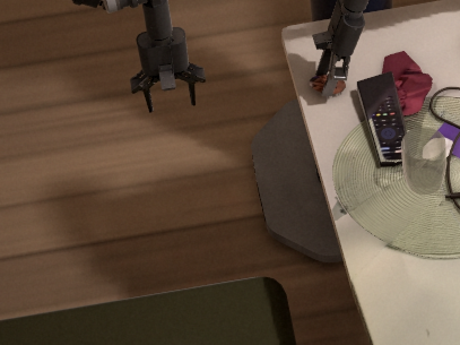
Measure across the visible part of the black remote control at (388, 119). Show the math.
Actual span ~ 7.3 cm
Edges: (367, 125), (403, 116)
Span in the image = sqrt((403 - 367)**2 + (125 - 116)**2) = 37 px
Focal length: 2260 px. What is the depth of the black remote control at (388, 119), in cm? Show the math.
Depth = focal length * actual span / span in the image = 2260 * 7.3 / 37 = 445.9 cm
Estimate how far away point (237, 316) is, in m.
4.441
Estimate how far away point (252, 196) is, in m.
5.298
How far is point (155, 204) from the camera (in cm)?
529.4
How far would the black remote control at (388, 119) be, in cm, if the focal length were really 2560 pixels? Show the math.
Depth = focal length * actual span / span in the image = 2560 * 7.3 / 37 = 505.1 cm
